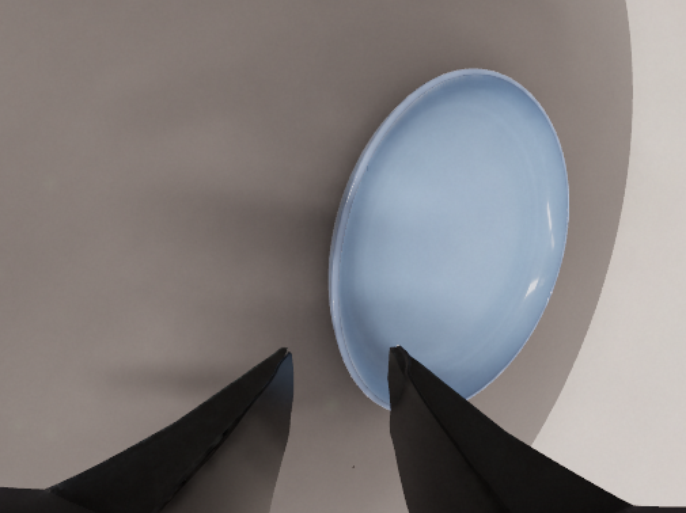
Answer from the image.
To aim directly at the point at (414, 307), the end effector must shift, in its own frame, down.
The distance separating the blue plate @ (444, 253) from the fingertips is 0.115 m.
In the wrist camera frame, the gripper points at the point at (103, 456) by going down.
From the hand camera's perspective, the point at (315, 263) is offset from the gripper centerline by 0.006 m up.
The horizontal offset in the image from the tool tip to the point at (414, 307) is 0.038 m to the right.
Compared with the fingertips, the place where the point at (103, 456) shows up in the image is lower.
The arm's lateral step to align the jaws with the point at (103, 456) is 0.125 m to the left.
